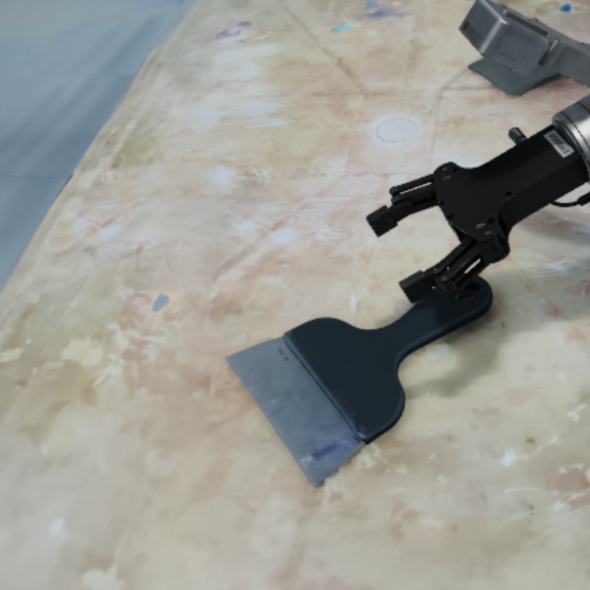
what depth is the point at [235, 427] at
681 millimetres or so.
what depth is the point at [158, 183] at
969 millimetres or so.
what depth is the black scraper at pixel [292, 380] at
701 millimetres or so.
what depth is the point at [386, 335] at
711 millimetres or so.
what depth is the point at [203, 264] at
844 millimetres or so.
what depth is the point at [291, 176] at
931 millimetres or so.
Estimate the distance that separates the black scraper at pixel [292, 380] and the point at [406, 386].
Around 99 millimetres, point to point.
